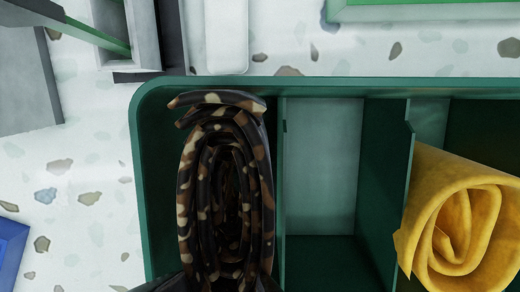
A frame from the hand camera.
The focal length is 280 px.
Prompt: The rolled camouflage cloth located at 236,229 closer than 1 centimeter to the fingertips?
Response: no

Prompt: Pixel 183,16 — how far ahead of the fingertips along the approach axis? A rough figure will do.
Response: around 12 centimeters

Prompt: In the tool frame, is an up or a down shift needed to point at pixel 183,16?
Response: up

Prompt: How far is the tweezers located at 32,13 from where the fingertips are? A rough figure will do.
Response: around 10 centimeters

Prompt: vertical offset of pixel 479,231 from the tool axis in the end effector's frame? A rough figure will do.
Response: 1 centimeter down

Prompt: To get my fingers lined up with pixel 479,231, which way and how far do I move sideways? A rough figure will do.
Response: 12 centimeters to the right

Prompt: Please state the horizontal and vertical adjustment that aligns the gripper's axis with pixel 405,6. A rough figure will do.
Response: 9 centimeters to the right and 9 centimeters up

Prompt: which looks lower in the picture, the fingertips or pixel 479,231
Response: the fingertips

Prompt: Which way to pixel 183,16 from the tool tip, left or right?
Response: left

